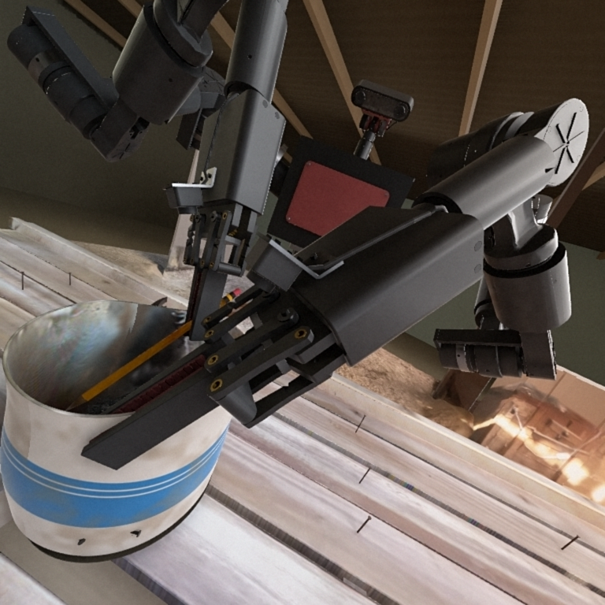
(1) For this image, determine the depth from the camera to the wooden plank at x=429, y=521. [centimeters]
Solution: 31.2 centimetres
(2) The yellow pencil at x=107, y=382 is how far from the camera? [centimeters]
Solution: 20.7 centimetres
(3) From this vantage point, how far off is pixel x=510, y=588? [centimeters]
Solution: 27.3 centimetres
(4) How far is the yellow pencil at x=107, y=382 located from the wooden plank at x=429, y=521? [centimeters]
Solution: 41.8 centimetres
